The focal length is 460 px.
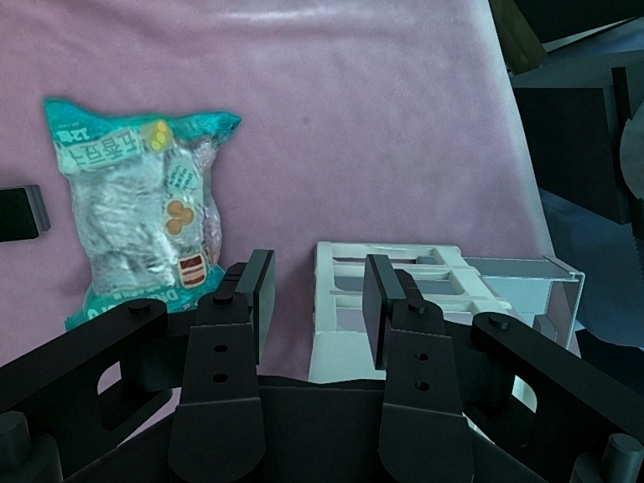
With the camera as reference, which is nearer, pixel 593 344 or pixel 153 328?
pixel 153 328

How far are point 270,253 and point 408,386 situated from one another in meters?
0.082

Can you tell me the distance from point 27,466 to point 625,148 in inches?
19.47

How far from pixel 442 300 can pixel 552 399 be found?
264 mm

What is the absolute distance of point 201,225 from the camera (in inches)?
17.39

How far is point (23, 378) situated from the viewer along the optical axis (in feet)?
0.269

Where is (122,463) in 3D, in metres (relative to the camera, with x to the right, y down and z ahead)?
(-0.029, 0.032, 0.066)

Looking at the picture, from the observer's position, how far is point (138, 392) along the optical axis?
109 millimetres

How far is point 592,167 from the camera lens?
49.2 centimetres

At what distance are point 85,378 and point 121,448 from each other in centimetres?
2.4

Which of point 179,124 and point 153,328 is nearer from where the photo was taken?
point 153,328

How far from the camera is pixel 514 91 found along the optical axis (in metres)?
0.631

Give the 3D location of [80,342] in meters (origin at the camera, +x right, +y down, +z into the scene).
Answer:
(-0.049, 0.020, 0.094)

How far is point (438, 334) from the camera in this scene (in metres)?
0.103

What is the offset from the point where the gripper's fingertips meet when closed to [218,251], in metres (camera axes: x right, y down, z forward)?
(-0.103, -0.004, 0.311)

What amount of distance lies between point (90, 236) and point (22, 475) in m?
0.409

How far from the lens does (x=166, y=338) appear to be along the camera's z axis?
106 millimetres

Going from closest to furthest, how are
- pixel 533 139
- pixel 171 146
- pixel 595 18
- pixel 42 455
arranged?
pixel 42 455 < pixel 171 146 < pixel 533 139 < pixel 595 18

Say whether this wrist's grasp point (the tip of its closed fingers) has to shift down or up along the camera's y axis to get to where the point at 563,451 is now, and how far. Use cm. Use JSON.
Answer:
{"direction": "down", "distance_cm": 2.5}

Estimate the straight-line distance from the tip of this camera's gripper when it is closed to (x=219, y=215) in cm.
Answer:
32.2

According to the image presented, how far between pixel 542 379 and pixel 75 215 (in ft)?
1.462

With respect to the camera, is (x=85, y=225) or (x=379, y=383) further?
(x=85, y=225)

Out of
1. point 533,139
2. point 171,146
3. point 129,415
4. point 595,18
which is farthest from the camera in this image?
point 595,18

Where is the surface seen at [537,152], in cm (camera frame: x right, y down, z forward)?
(28.7, -11.9, 61.9)

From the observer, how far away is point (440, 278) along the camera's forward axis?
41.5cm

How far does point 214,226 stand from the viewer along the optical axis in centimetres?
45.7

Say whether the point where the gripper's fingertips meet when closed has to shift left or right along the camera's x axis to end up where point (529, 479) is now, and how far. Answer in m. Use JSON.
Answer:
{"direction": "right", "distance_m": 0.031}
